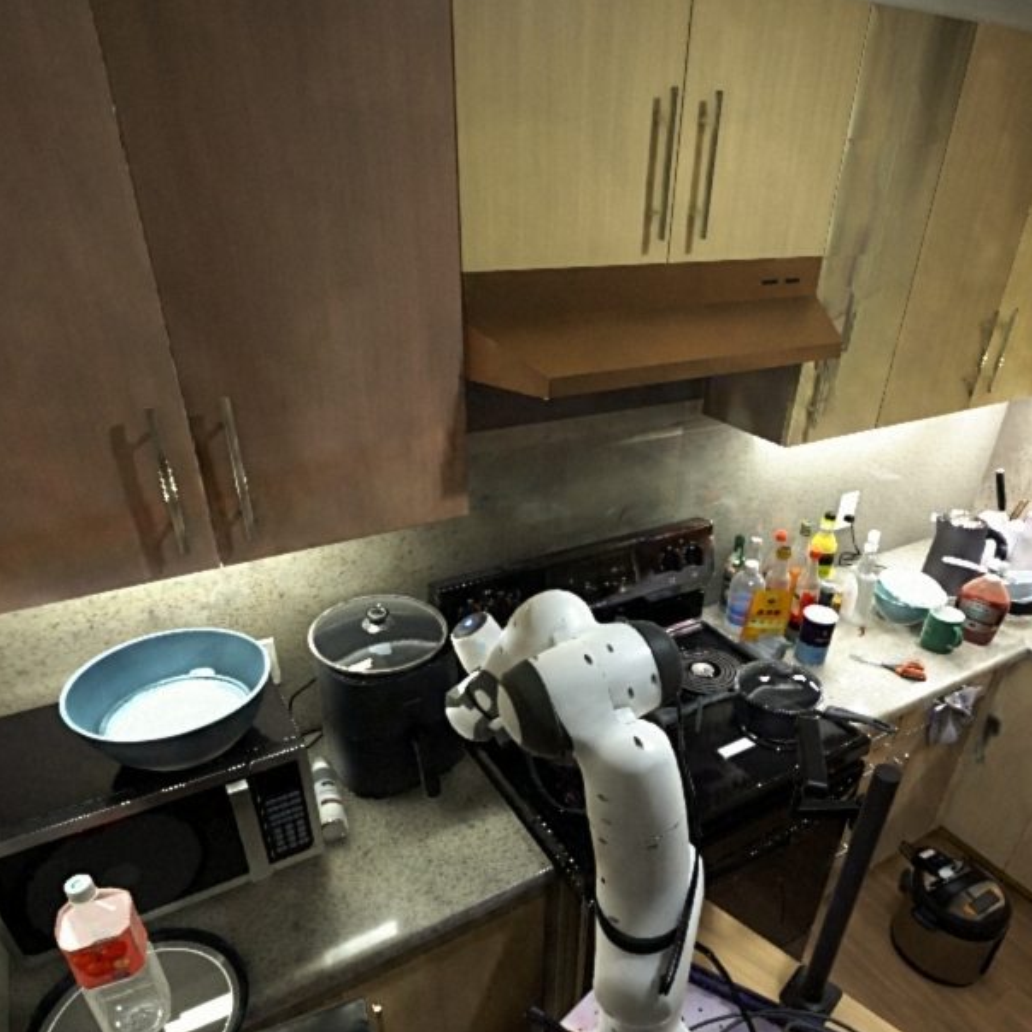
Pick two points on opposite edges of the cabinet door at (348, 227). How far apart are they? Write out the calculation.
Physical size ≈ 40.7 cm
Edges: (152, 269), (457, 205)
Apparent size = √((457 − 152)² + (269 − 205)²) = 312 px
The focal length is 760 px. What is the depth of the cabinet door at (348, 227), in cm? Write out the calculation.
Depth = focal length × physical size ÷ apparent size = 760 × 40.7 ÷ 312 = 99.1 cm
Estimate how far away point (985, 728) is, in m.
2.31
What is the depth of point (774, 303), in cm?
143.7
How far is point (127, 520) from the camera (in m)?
1.02
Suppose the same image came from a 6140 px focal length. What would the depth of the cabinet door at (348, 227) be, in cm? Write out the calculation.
Depth = focal length × physical size ÷ apparent size = 6140 × 40.7 ÷ 312 = 801.0 cm
